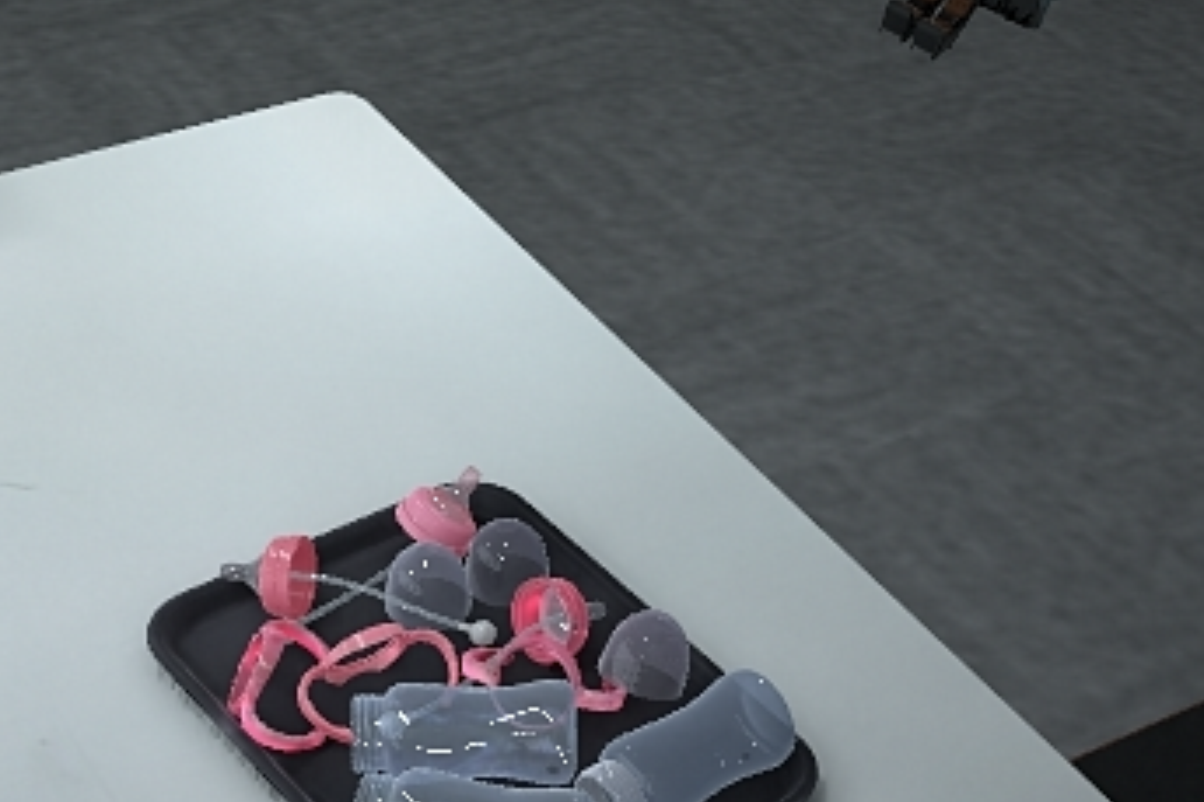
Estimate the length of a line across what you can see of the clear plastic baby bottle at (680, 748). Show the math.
Physical size ≈ 5.9 cm
Endpoints: (663, 718), (708, 798)
Size in pixels = √((708 - 663)² + (798 - 718)²) = 92 px
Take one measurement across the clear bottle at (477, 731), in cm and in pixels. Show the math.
Physical size ≈ 14.5 cm
Endpoints: (350, 731), (576, 731)
Size in pixels = 576 - 350 = 226 px
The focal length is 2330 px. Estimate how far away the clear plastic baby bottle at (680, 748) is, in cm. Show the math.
Distance = focal length · physical size / size in pixels = 2330 · 5.9 / 92 = 149.4 cm
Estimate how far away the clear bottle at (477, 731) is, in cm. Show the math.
Distance = focal length · physical size / size in pixels = 2330 · 14.5 / 226 = 149.5 cm
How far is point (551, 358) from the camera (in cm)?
190.8
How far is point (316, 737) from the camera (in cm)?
155.0
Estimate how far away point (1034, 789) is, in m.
1.567
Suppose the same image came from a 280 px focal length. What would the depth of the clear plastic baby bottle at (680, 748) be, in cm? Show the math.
Distance = focal length · physical size / size in pixels = 280 · 5.9 / 92 = 18.0 cm
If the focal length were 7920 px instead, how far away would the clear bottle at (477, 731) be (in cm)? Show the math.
Distance = focal length · physical size / size in pixels = 7920 · 14.5 / 226 = 508.1 cm
